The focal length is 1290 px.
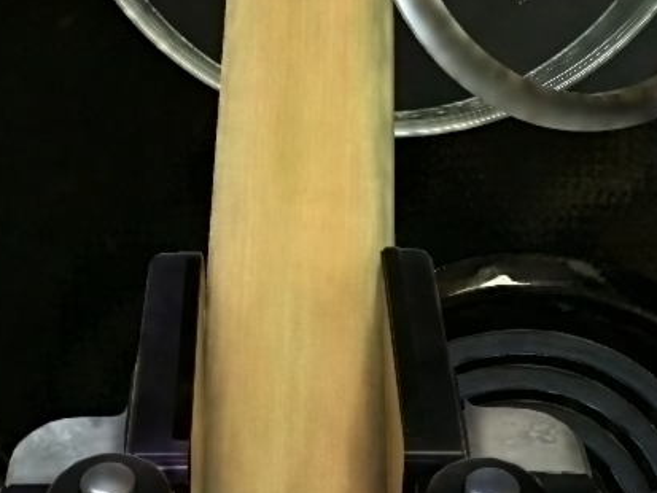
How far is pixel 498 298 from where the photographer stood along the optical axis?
434 millimetres

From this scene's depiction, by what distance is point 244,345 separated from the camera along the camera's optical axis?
15.2 centimetres

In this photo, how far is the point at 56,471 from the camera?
129 mm

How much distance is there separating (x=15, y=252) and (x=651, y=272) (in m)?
0.21

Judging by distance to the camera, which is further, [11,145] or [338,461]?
[11,145]

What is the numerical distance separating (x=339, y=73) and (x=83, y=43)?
270mm

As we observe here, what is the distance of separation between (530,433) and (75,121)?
0.31m

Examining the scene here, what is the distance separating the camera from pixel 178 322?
5.72 inches

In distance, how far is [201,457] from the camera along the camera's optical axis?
0.14m

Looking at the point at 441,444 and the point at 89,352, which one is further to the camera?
the point at 89,352

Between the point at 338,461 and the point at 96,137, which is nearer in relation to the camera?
the point at 338,461

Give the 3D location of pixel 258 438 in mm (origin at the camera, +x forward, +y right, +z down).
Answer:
(149, -8, 22)

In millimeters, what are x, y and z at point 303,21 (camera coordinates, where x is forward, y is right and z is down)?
(166, -3, -29)

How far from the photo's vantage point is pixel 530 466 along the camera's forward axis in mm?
130

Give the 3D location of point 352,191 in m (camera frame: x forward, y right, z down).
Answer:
(0.159, 0.003, -0.007)

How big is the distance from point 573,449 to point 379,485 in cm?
2.6

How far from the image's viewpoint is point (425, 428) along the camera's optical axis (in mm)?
131

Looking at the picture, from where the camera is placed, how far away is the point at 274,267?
0.15 m

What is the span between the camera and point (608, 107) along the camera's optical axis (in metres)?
0.38

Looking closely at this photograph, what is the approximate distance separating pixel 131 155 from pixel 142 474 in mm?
310

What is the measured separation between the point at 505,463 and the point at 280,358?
0.118ft
